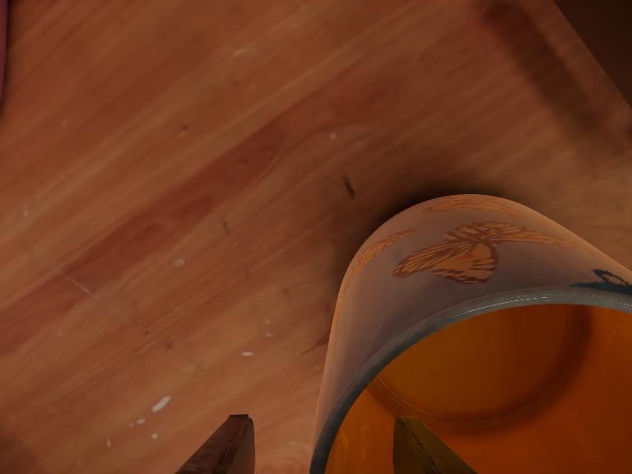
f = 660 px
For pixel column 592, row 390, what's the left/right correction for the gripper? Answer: 3.3 inches right or so.
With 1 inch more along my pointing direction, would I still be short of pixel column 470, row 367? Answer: yes
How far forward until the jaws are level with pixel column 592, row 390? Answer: Pixel column 592, row 390: 1.6 inches.
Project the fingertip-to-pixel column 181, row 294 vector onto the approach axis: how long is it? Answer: It's 3.2 inches.
